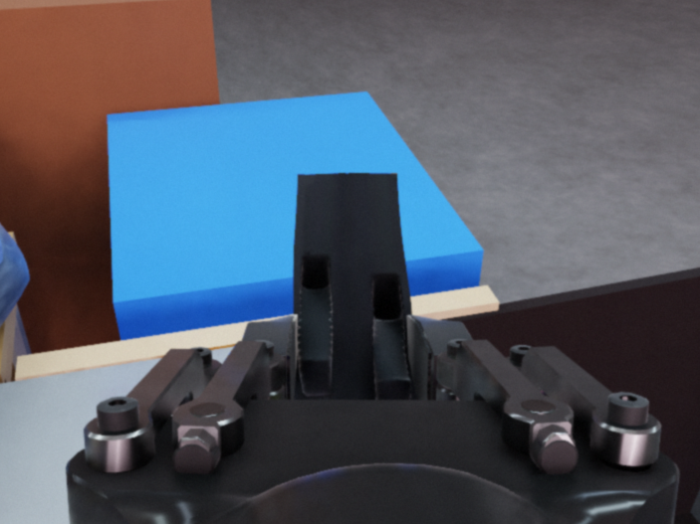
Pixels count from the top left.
### Need depth of pixel x=411, y=458 from the camera. (in cm) Roughly is fine. Just the number.
12

### camera to pixel x=378, y=456 distance pls
(in cm) Roughly is fine. Just the number.
12

### Pick the farther one: pixel x=671, y=360 or pixel x=69, y=147.
pixel x=69, y=147

### Next: pixel x=53, y=257 or pixel x=242, y=391, which is closer to the camera?
pixel x=242, y=391

### Depth estimate for pixel x=422, y=436, please. (in cm) Roughly is fine. Just the number.
13

